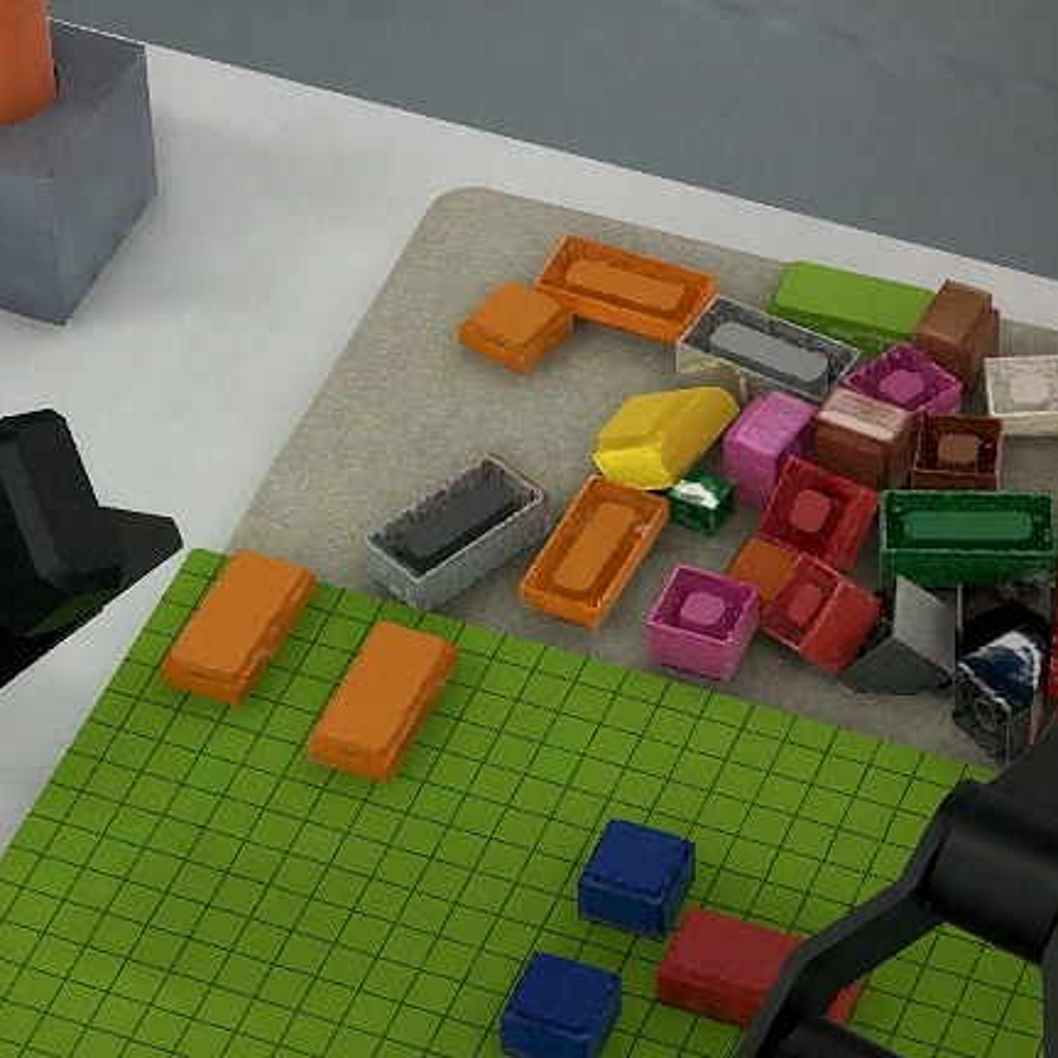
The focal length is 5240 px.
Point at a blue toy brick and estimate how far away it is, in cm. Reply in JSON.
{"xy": [618, 890], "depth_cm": 180.3}
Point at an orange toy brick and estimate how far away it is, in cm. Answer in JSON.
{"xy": [593, 547], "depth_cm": 193.9}
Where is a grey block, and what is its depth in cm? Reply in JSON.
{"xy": [45, 189], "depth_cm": 207.1}
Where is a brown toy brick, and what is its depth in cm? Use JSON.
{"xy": [963, 324], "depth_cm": 198.6}
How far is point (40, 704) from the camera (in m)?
1.980
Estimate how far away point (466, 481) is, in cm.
195.7
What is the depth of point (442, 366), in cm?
202.8
